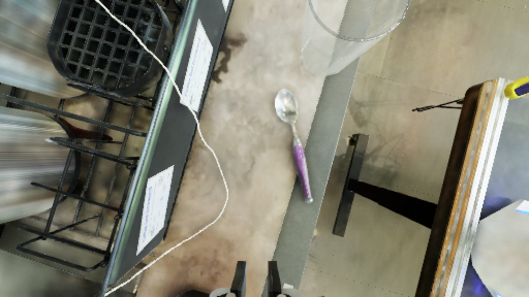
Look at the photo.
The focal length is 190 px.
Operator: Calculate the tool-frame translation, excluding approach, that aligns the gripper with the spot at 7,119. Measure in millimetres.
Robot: left by 287 / up by 132
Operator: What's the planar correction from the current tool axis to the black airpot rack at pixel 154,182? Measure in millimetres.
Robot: left by 116 / up by 61
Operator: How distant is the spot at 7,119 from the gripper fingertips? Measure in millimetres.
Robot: 323
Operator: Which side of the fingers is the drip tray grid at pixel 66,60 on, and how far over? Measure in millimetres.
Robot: left by 187
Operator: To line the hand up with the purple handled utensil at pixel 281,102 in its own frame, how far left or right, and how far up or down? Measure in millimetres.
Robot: right by 30 / up by 172
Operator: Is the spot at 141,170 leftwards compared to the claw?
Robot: Yes
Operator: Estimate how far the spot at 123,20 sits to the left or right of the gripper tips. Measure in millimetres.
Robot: left by 132
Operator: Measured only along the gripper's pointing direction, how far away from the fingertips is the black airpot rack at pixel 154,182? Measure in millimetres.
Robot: 66
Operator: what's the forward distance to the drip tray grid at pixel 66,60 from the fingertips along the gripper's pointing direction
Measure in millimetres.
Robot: 31
